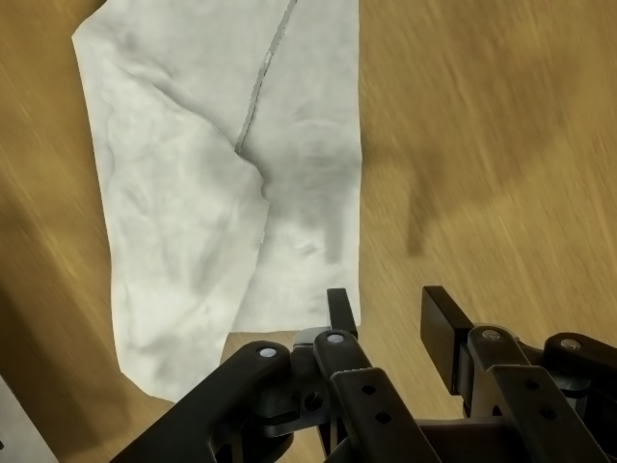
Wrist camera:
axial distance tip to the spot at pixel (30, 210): 3.3 centimeters
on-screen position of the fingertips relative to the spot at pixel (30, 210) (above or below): below
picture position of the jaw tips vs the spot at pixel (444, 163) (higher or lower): lower
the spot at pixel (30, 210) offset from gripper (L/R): 14.3 centimeters left
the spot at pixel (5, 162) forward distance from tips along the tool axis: 3.3 centimeters
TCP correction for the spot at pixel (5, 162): 14.9 centimeters left, 5.2 centimeters up
